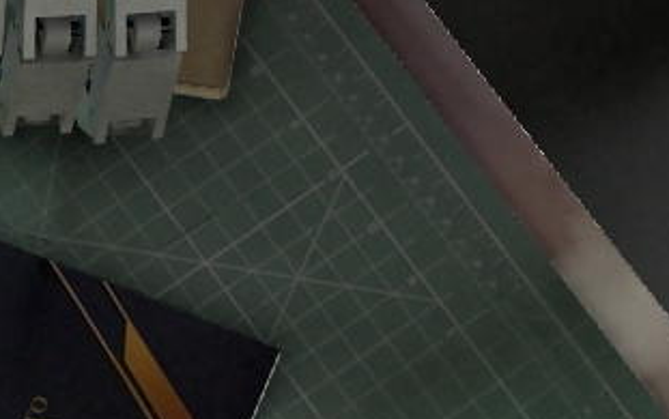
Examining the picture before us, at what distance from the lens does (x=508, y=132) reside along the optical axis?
153.1 cm

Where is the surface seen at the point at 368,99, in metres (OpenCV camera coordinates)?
(0.013, -0.043, 1.529)

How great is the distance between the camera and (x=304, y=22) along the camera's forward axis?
1537mm

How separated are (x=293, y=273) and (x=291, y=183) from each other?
0.119 ft

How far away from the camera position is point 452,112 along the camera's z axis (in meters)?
1.53

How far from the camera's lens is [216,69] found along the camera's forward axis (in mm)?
1514

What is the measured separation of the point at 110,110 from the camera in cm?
146.2

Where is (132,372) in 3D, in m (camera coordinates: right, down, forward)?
(-0.076, 0.062, 1.486)

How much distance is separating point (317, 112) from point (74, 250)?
0.358ft

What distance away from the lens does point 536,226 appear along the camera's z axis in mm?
1520

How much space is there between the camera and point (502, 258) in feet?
4.96

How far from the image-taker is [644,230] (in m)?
1.98

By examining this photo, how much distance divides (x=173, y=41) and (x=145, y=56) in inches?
0.47

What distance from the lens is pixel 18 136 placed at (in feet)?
4.98

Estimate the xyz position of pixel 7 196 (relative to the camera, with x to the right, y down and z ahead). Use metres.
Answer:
(-0.125, -0.005, 1.511)
